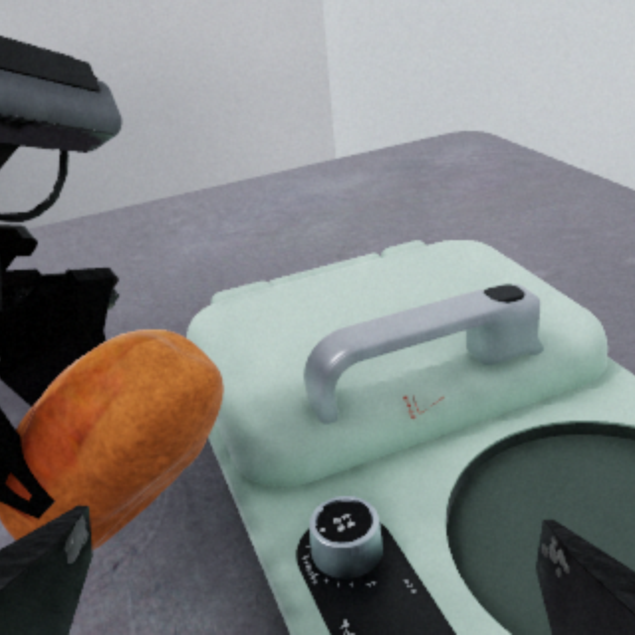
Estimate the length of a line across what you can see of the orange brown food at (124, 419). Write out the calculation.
Actual size ≈ 8.9 cm
Edge pixels: (10, 534), (198, 346)
Size in pixels = √((198 - 10)² + (534 - 346)²) = 266 px
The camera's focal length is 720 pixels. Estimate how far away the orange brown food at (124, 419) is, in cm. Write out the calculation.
Depth = focal length × actual size / size in pixels = 720 × 8.9 / 266 = 24.1 cm
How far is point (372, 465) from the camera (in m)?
0.39
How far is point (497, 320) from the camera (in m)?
0.39
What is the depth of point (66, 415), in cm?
22.4
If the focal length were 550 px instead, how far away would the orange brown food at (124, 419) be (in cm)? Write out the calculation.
Depth = focal length × actual size / size in pixels = 550 × 8.9 / 266 = 18.4 cm
